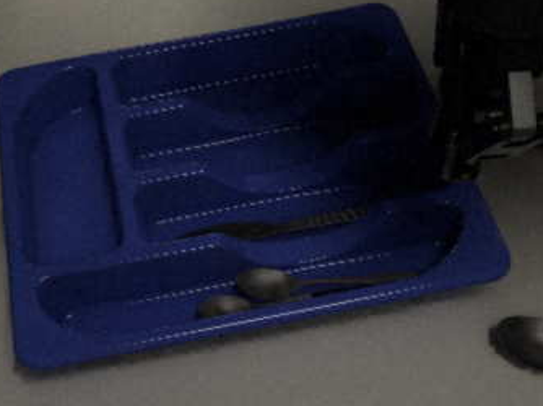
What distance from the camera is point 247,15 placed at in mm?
799

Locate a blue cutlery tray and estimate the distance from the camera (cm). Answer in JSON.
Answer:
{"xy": [199, 158], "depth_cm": 69.6}

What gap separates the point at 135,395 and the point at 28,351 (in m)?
0.082

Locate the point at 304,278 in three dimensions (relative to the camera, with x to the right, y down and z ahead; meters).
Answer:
(0.024, 0.056, 0.628)

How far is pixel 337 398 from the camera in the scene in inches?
22.59

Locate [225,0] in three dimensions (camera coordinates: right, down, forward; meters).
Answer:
(-0.045, -0.192, 0.811)

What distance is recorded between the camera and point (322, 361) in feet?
1.936

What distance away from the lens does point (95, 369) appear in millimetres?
583

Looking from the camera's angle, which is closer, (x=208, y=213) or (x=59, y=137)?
(x=208, y=213)

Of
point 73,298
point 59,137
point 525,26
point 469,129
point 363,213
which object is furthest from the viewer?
point 59,137

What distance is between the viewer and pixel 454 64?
0.479m

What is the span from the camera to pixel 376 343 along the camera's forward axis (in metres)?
0.599

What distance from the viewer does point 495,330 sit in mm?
607

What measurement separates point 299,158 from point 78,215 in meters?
0.185

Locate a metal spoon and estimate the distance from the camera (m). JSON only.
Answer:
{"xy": [278, 285], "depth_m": 0.622}

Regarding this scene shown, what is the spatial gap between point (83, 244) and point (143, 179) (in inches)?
2.86

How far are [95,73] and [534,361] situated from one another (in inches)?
15.92

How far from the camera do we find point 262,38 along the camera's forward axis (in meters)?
0.724

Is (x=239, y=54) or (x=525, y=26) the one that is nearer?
(x=525, y=26)
